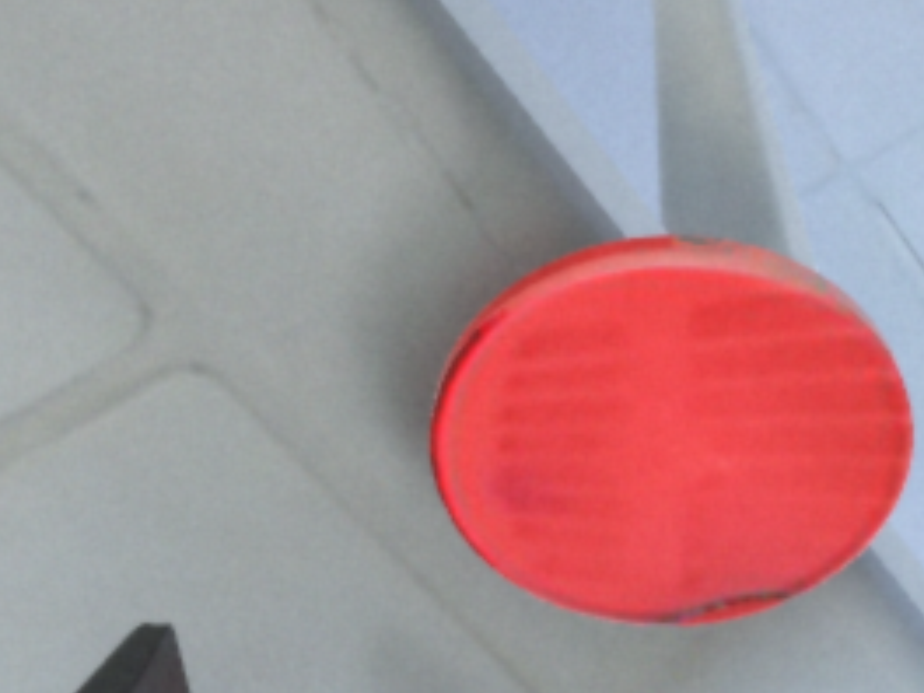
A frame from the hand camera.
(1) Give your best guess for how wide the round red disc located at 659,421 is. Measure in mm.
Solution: Approximately 50 mm.
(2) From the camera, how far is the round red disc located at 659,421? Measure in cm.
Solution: That's 13.5 cm.
